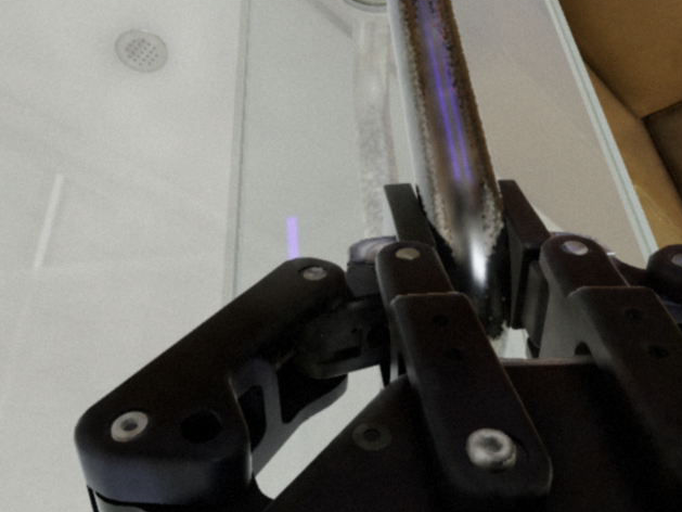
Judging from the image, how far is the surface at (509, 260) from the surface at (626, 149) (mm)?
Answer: 797mm.
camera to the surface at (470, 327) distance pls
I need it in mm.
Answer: 96mm.
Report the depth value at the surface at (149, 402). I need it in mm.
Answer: 87mm.
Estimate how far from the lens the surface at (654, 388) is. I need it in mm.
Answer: 83mm.
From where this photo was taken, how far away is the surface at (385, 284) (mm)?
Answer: 116mm.
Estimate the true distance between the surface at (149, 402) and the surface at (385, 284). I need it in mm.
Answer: 47mm.
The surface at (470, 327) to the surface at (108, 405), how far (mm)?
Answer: 52mm.
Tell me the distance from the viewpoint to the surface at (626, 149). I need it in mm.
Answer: 856mm.
